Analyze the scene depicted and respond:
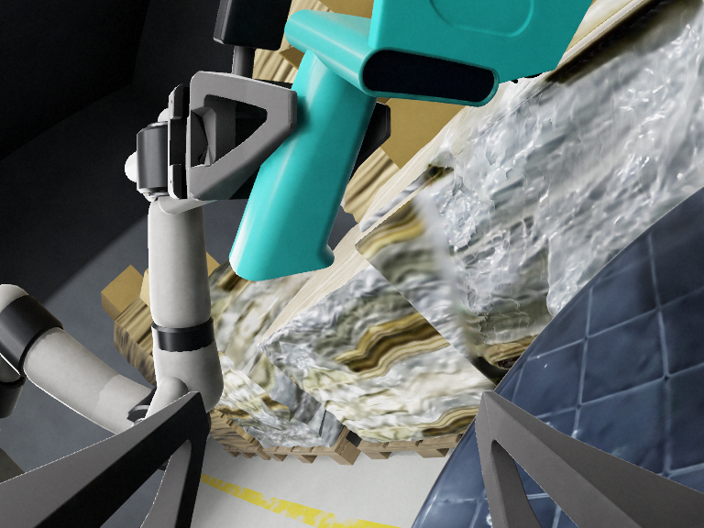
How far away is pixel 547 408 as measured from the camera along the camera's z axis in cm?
41.3

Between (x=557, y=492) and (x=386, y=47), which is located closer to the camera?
(x=557, y=492)

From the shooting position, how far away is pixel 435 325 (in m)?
0.944

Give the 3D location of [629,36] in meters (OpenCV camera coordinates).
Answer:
(0.381, -0.315, 0.419)

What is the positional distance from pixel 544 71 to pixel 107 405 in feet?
1.574

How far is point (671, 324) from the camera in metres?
0.341

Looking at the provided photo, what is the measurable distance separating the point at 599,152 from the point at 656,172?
93mm

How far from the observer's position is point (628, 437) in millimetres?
293

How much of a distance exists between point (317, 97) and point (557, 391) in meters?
0.423

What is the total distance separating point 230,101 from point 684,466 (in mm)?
403

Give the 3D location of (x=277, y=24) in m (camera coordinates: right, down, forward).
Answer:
(-0.046, -0.152, 0.229)

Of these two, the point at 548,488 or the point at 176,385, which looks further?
the point at 176,385

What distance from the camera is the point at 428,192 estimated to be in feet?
2.393

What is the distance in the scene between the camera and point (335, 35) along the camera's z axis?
0.131m

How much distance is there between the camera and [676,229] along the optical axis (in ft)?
1.412

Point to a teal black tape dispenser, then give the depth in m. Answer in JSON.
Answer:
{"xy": [431, 14], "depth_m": 0.117}

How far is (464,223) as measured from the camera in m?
0.720

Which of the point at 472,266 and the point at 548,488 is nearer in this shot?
the point at 548,488
